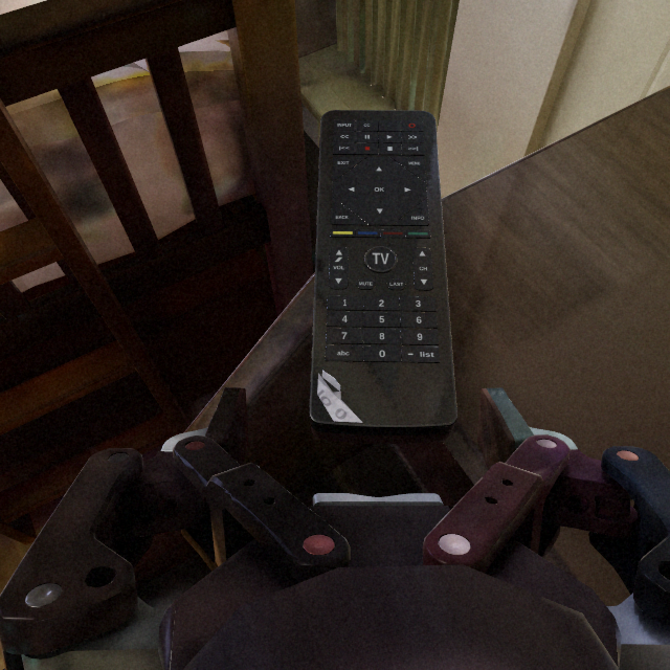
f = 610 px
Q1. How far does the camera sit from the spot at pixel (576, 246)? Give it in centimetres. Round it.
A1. 28

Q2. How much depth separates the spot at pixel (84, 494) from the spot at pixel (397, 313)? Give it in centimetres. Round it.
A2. 9

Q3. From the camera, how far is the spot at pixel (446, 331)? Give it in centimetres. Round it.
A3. 23

